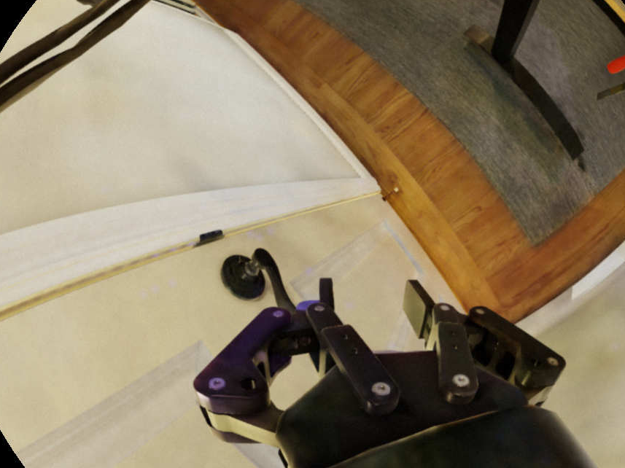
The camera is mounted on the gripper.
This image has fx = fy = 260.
L/R offset from the gripper to point <313, 203>:
left 6 cm
L/R offset from the gripper to point <311, 367>:
left 5 cm
L/R offset from the gripper to point <256, 252>:
left 11 cm
vertical error from the gripper's centerline to point <311, 367>, wrist view:
down 17 cm
